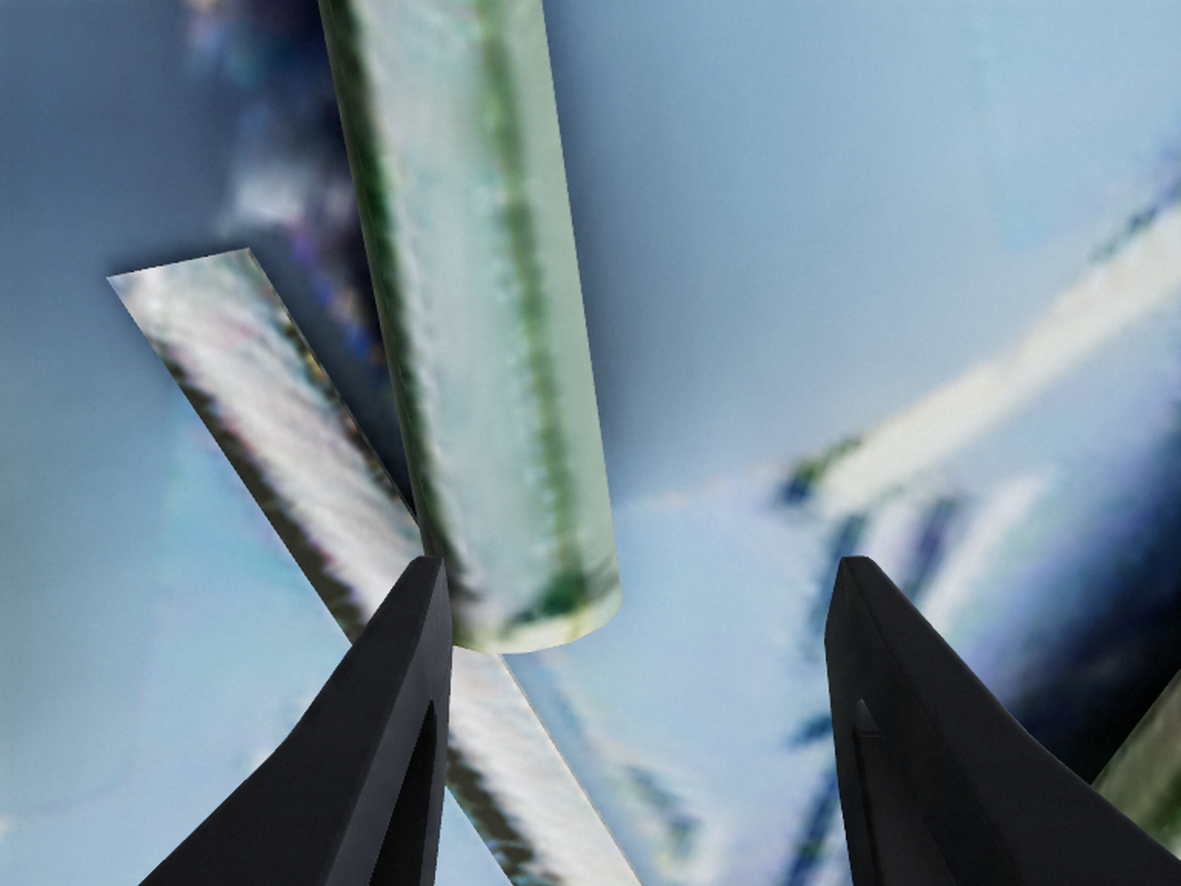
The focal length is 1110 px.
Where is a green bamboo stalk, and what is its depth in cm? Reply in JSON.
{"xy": [479, 208], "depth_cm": 14.8}
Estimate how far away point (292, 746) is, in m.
0.086
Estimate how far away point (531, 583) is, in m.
0.164
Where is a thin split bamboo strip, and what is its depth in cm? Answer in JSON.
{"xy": [220, 374], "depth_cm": 18.2}
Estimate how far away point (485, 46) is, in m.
0.143
